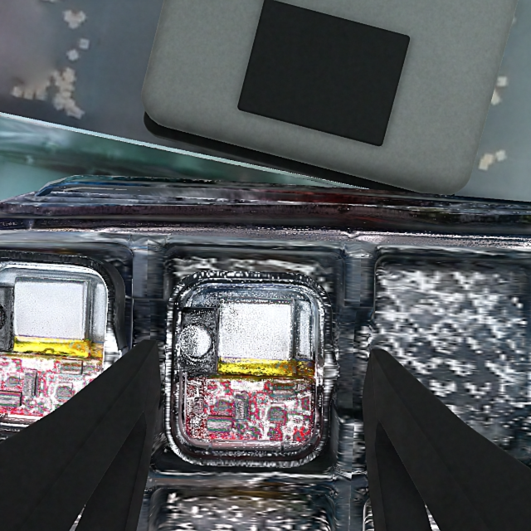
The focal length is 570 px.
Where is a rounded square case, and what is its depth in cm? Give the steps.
Location: (244, 324)
Edge pixels: (249, 466), (255, 271)
Size in pixels = sqrt((255 - 249)^2 + (466 - 271)^2) = 195 px
Physical size ≈ 4.4 cm
Distance from the camera = focal length * physical size / size in pixels = 570 * 4.4 / 195 = 12.9 cm
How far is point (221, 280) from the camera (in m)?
0.131
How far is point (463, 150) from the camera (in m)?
0.759
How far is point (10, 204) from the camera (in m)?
0.142
